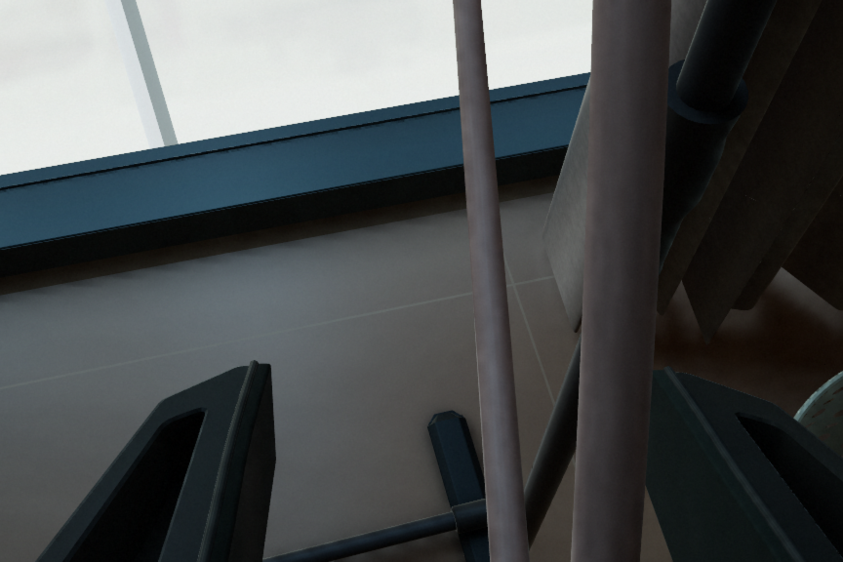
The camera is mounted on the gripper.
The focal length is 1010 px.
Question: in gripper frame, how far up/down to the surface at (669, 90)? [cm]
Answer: 3.7 down

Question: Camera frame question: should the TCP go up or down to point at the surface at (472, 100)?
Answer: up

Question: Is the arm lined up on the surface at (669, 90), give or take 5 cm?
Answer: no

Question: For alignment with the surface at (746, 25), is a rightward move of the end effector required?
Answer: yes

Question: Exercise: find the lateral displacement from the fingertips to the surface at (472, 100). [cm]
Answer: 0.4 right

